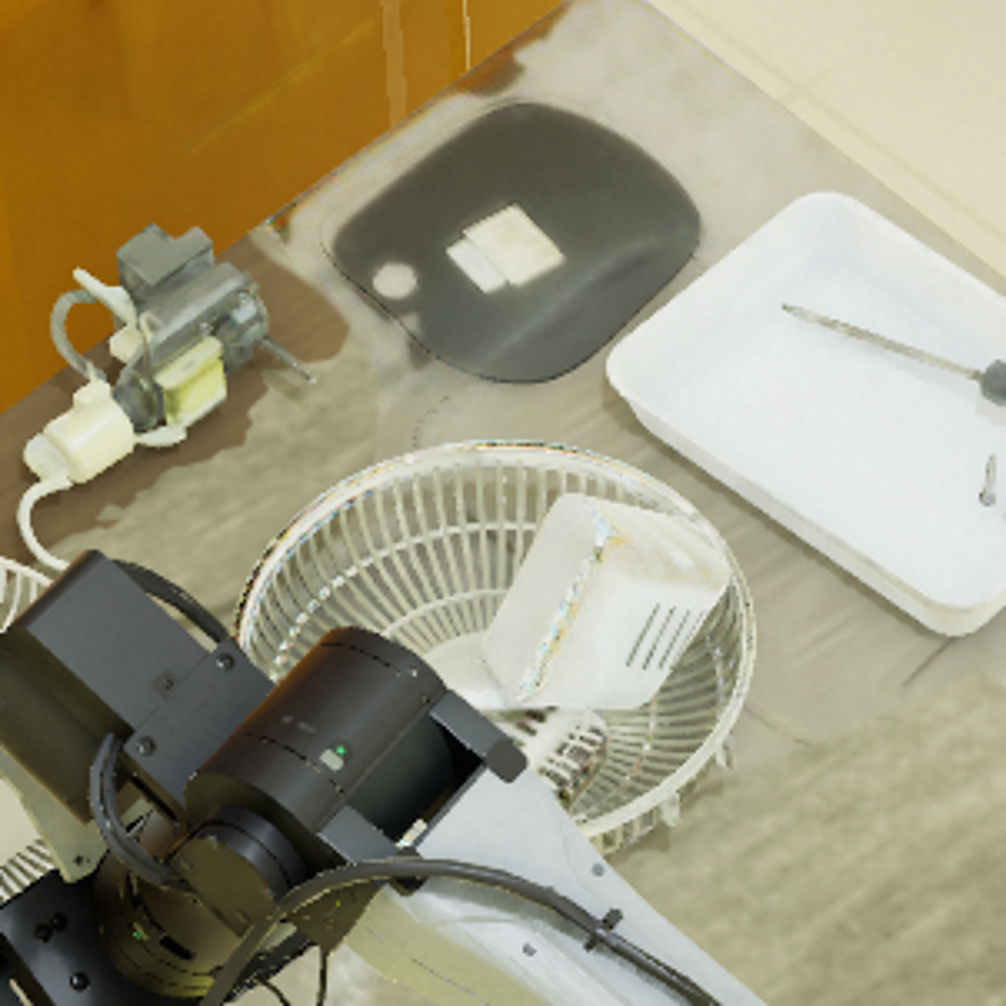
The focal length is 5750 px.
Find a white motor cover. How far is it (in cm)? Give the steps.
Position in the image: (617, 614)
Edge pixels: (556, 706), (655, 513)
Size in pixels = sqrt((655 - 556)^2 + (706 - 513)^2) = 217 px
Actual size ≈ 8.9 cm
Depth = focal length * actual size / size in pixels = 5750 * 8.9 / 217 = 235.8 cm
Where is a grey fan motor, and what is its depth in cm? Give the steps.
Position in the image: (198, 321)
Edge pixels: (113, 287), (180, 439)
Size in pixels = sqrt((180 - 113)^2 + (439 - 287)^2) = 166 px
Actual size ≈ 7.4 cm
Depth = focal length * actual size / size in pixels = 5750 * 7.4 / 166 = 256.3 cm
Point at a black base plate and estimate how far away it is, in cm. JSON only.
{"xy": [527, 241], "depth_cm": 256.8}
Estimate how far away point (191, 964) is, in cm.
176.8
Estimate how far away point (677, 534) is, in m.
2.369
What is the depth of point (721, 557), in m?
2.369
